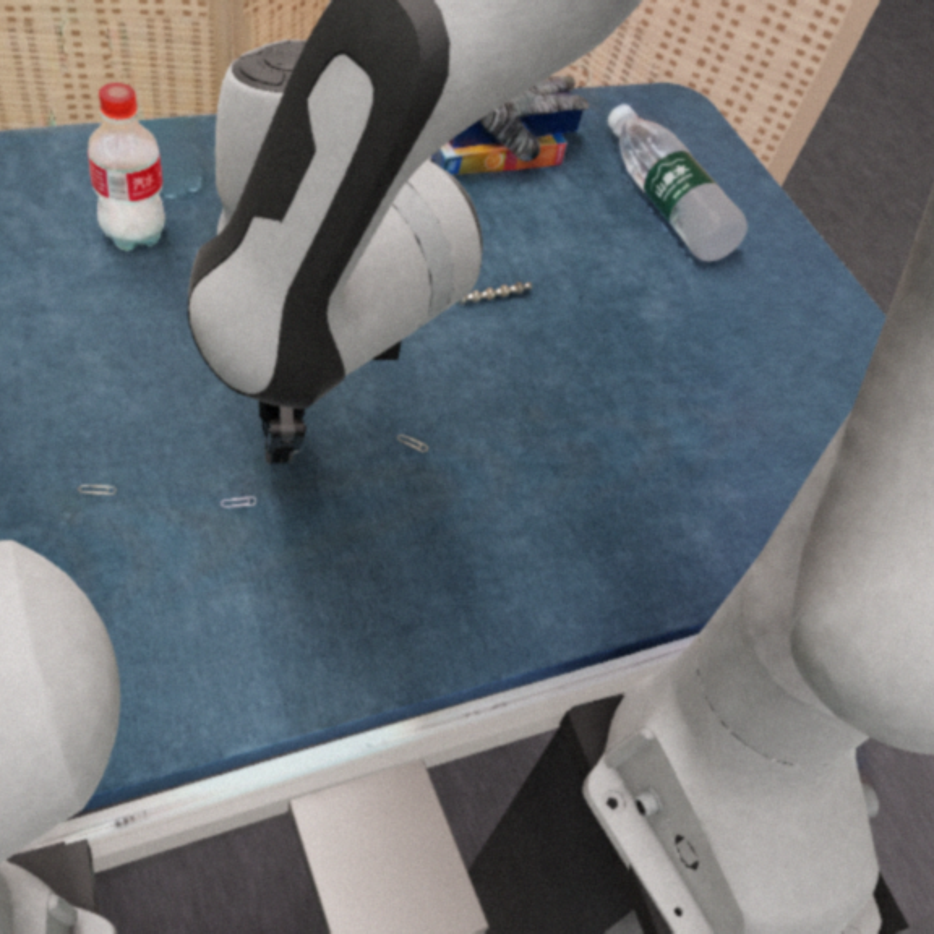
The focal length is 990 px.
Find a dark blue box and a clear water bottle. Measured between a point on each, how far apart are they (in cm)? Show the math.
Dark blue box: pixel (539, 124), depth ~ 111.3 cm
Clear water bottle: pixel (654, 158), depth ~ 109.5 cm
Difference in the image plane ~ 13.3 cm
Depth difference = 111.3 - 109.5 = 1.8 cm
Straight-line distance = sqrt(difference in the image plane**2 + depth difference**2) = sqrt(13.3**2 + 1.8**2) = 13.4 cm
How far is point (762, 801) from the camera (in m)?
0.592
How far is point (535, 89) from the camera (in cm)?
111.9
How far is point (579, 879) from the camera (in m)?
0.788
